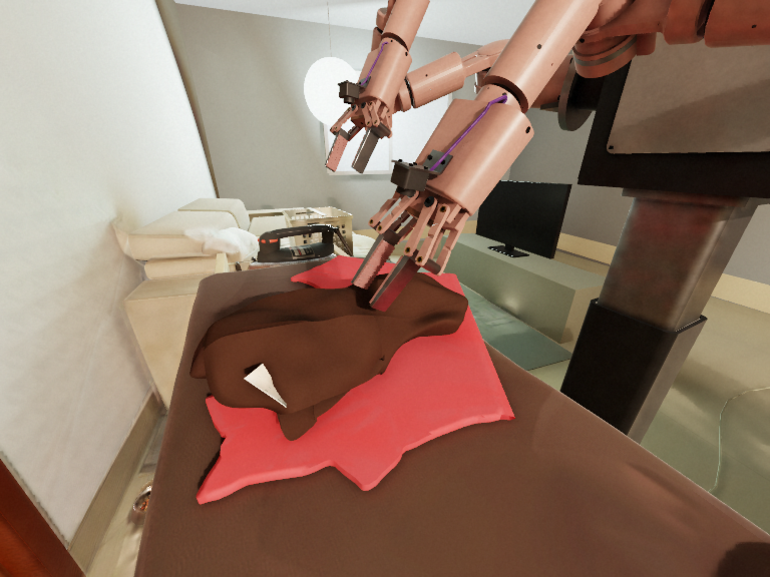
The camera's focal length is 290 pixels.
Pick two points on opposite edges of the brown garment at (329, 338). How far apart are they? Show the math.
Physical size ≈ 12.1 cm
Edge pixels: (296, 289), (360, 384)
Size in the image = sqrt((360 - 296)^2 + (384 - 289)^2) = 115 px
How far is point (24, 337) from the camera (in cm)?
78.5
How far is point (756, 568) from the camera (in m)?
0.170
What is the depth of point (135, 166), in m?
1.547
